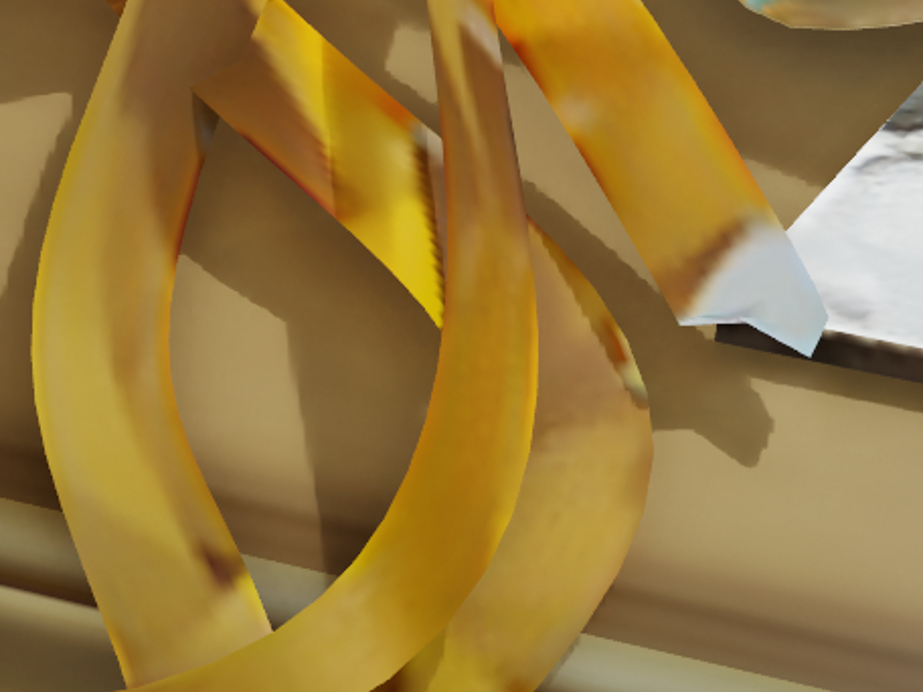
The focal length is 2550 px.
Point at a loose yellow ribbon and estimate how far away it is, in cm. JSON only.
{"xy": [537, 425], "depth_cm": 29.6}
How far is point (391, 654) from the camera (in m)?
0.26
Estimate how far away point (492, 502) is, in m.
0.27
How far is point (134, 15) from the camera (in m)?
0.32
